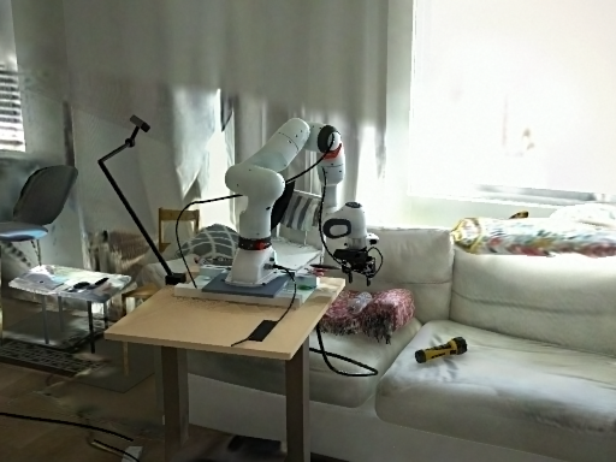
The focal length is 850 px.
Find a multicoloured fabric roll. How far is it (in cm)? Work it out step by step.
Pixel: (548, 238)
Edge pixels: (532, 260), (534, 217)
Apparent size = sqrt((534 - 532)^2 + (260 - 217)^2) = 43 px
True size: about 17.9 cm
Distance = focal length * true size / apparent size = 850 * 17.9 / 43 = 353.8 cm
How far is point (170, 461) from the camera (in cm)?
294.5
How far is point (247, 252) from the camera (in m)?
2.966
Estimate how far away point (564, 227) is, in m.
3.357
